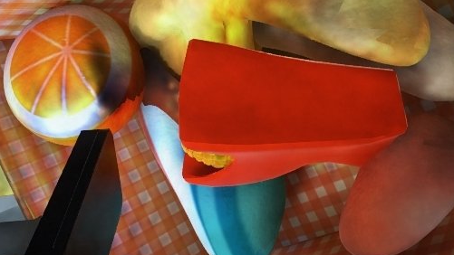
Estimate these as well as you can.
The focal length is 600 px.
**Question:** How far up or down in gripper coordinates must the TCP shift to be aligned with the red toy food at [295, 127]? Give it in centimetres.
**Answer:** Go 1.9 centimetres down.

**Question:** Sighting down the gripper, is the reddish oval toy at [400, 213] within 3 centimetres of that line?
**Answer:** no

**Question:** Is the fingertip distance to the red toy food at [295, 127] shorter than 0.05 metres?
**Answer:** yes

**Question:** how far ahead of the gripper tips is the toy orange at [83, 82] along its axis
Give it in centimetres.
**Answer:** That'd be 8.4 centimetres.

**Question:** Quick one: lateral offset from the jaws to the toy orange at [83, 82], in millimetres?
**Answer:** 77 millimetres to the left, roughly.

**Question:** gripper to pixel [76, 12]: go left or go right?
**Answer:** For pixel [76, 12], it's left.

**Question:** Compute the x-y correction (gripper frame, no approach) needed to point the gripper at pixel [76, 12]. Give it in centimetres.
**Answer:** Move the gripper 8.3 centimetres to the left and 1.4 centimetres down.

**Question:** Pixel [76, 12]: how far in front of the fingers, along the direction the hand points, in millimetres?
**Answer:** Roughly 108 millimetres ahead of the tips.

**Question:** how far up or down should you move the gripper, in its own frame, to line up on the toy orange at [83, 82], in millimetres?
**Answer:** It's 33 millimetres down in the gripper's frame.

